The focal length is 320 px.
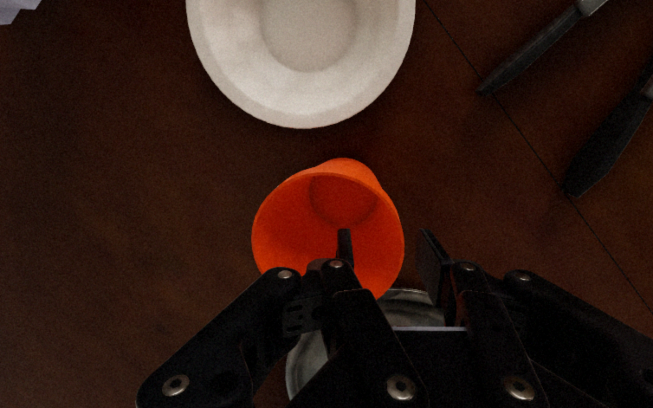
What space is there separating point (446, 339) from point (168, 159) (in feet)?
0.801

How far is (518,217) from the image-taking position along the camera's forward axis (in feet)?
0.772

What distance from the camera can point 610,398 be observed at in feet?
0.271

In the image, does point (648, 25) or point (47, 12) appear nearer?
point (648, 25)

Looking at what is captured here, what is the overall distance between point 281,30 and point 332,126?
0.243ft

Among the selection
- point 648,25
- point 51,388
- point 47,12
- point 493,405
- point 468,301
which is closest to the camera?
point 493,405

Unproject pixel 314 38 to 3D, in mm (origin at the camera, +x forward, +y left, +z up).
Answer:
(211, 7, 114)

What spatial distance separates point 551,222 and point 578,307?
16.2 cm

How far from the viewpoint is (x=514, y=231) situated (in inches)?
9.42

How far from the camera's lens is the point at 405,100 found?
21.9 cm

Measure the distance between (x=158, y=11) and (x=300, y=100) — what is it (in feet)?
0.399

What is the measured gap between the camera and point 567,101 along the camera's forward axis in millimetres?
203

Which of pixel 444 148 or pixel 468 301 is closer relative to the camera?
pixel 468 301

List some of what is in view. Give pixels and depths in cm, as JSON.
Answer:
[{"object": "white round dish", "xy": [322, 7], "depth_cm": 20.3}]

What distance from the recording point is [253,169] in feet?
0.832

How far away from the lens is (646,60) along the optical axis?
187 mm

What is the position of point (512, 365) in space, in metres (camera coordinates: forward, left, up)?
(0.074, -0.043, -0.036)

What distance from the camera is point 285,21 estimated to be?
0.688ft
